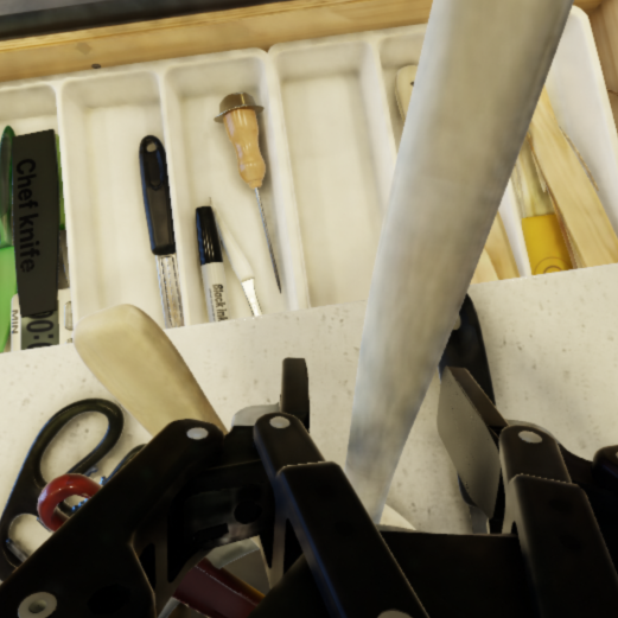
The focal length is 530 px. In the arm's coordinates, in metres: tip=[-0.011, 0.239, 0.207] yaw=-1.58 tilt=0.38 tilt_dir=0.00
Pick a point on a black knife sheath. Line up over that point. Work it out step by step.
Black knife sheath: pixel (44, 233)
Where the gripper would land: (328, 377)
Offset right in the picture ≈ -0.245 m
Offset up in the picture ≈ 0.109 m
Picture right, in the arm's axes = (cos(yaw), sin(yaw)) = (cos(-1.58), sin(-1.58)) = (-0.009, -1.000)
Picture up, in the arm's axes = (-sin(yaw), cos(yaw)) = (1.000, -0.009)
Move = offset right × picture right + offset up × picture up = -0.245 × (-0.009, -1.000) + 0.109 × (1.000, -0.009) = (0.111, 0.244) m
Target = tip + move = (-0.011, 0.239) + (0.111, 0.244) = (0.100, 0.483) m
Length of the move = √(0.111² + 0.244²) = 0.268 m
Already lined up (within 0.02 m)? 0.268 ≥ 0.02, so no
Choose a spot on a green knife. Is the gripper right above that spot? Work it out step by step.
Green knife: pixel (2, 304)
Where the gripper would land: (328, 377)
Offset right in the picture ≈ -0.278 m
Offset up in the picture ≈ 0.043 m
Picture right, in the arm's axes = (cos(yaw), sin(yaw)) = (cos(-1.58), sin(-1.58)) = (-0.009, -1.000)
Picture up, in the arm's axes = (-sin(yaw), cos(yaw)) = (1.000, -0.009)
Move = offset right × picture right + offset up × picture up = -0.278 × (-0.009, -1.000) + 0.043 × (1.000, -0.009) = (0.046, 0.278) m
Target = tip + move = (-0.011, 0.239) + (0.046, 0.278) = (0.035, 0.517) m
Length of the move = √(0.046² + 0.278²) = 0.282 m
Lined up (within 0.02 m)? 0.282 ≥ 0.02, so no
